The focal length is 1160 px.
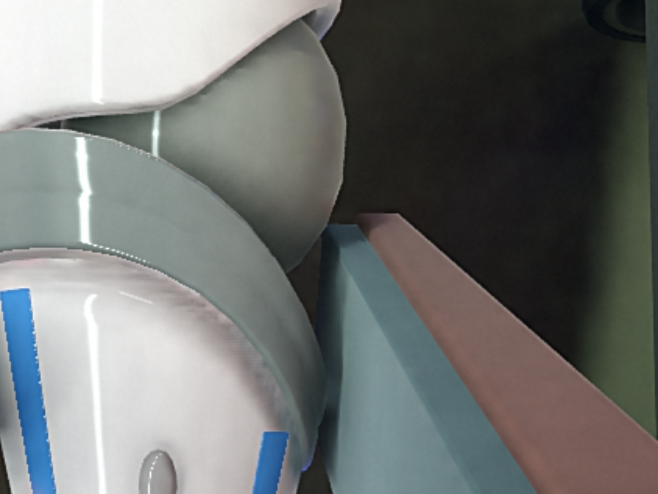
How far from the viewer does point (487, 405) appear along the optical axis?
0.220 feet

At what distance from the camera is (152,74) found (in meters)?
0.089

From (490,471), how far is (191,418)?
0.104 feet

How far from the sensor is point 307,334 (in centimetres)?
9.1

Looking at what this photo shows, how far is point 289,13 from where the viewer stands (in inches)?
3.72

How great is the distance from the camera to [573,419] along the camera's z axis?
0.065 meters

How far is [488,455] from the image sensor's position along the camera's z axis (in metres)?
0.061

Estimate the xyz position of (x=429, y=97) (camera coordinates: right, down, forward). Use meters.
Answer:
(0.070, -0.106, 0.876)

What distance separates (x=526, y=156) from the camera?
0.880m

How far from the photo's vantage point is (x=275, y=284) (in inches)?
3.46

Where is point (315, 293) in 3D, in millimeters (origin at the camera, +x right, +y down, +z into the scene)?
(-10, 34, 840)

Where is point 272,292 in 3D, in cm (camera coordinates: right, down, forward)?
(-0.4, 0.3, 8.8)

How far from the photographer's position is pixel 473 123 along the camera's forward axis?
0.878m
